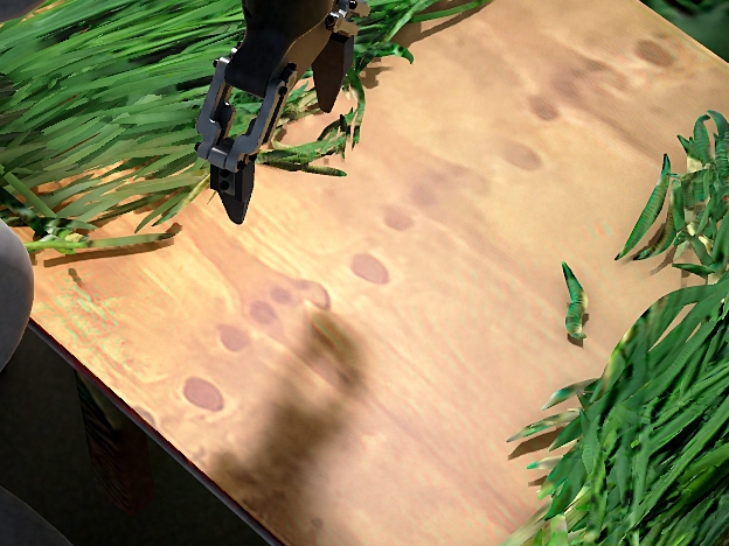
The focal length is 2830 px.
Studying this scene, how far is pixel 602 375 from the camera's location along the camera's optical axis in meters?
1.569

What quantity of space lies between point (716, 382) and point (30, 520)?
59.6cm

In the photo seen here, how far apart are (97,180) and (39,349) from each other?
0.726 metres

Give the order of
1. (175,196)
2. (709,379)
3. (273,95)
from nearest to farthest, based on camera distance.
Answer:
1. (273,95)
2. (709,379)
3. (175,196)

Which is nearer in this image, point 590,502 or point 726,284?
point 590,502

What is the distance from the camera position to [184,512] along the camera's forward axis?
2302 mm

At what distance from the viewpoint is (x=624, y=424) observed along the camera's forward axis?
157.6 cm

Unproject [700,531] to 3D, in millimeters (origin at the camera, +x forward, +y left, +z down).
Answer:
(1556, -184, 142)

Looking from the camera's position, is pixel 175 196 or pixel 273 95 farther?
pixel 175 196

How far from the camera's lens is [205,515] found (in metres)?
2.301

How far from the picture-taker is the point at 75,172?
171.2 centimetres

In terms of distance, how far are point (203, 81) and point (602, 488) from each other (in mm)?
397

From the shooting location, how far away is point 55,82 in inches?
69.48

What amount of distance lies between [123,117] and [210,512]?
626mm

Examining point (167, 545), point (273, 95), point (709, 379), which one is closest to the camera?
point (273, 95)

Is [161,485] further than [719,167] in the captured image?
Yes

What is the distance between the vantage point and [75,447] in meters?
2.342

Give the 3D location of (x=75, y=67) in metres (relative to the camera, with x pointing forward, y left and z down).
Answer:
(1.757, 0.180, -0.128)

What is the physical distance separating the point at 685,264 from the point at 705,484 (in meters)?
0.158

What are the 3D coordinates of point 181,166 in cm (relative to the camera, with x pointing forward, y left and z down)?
(173.4, 11.2, -6.6)

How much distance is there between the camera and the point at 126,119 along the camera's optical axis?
68.66 inches

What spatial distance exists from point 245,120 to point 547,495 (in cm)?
35.0

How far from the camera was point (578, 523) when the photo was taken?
4.995 ft
